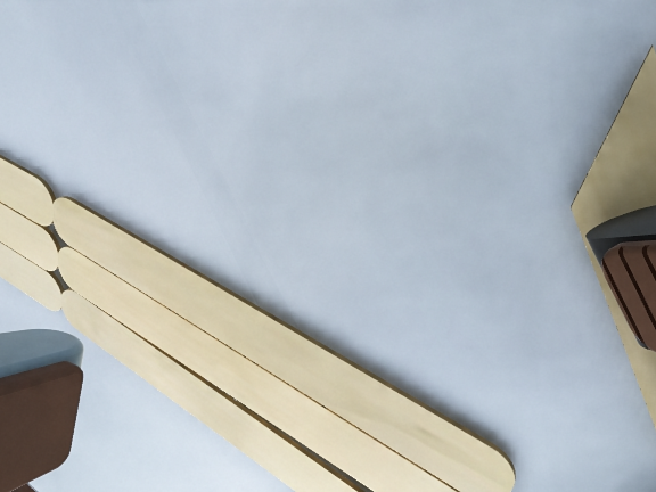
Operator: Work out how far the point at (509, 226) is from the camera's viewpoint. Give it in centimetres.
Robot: Approximately 9.3 cm.
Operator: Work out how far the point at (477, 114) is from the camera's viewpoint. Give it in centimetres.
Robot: Approximately 8.8 cm.
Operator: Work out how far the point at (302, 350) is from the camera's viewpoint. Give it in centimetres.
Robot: Approximately 12.4 cm.
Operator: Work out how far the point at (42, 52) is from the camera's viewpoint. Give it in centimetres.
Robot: Approximately 13.1 cm.
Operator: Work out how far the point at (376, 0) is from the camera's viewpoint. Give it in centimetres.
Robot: Approximately 8.8 cm.
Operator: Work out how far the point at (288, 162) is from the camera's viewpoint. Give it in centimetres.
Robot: Approximately 10.9 cm.
